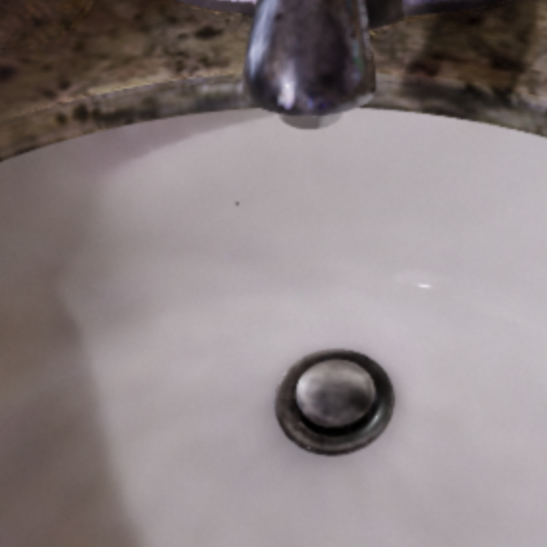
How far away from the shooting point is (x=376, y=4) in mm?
413

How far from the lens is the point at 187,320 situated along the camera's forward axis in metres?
0.52

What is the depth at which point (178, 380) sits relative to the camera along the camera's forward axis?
1.655ft

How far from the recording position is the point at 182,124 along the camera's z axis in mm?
477

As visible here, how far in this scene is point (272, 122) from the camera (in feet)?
1.59

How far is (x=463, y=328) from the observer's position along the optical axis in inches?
20.07

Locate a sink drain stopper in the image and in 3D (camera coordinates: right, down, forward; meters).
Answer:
(332, 386), at (0.028, 0.054, 0.489)

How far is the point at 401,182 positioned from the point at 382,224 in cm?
2.8

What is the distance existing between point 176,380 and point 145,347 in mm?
23

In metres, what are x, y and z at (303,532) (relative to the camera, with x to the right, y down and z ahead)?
(0.013, 0.114, 0.450)

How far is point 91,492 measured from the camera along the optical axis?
455 millimetres

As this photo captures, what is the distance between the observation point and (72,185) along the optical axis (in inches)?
18.74

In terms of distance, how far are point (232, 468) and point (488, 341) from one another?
0.14 m

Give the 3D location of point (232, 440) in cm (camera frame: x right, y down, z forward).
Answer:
(-1.9, 7.8, 48.5)
